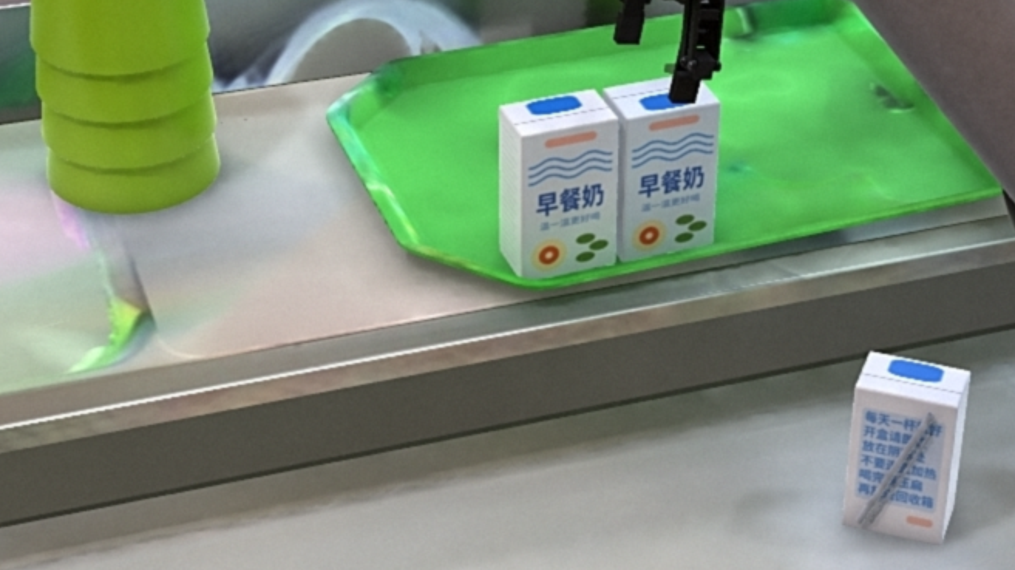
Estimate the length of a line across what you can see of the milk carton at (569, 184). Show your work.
Real size ≈ 7.2 cm
Endpoints: (499, 184), (617, 184)
Apparent size = 617 - 499 = 118 px
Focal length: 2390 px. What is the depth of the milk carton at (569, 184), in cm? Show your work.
Depth = focal length * real size / apparent size = 2390 * 7.2 / 118 = 145.8 cm
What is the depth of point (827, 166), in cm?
158.8
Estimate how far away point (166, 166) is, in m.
1.495
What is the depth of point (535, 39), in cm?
168.6
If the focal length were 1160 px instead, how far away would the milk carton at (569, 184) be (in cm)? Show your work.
Depth = focal length * real size / apparent size = 1160 * 7.2 / 118 = 70.8 cm
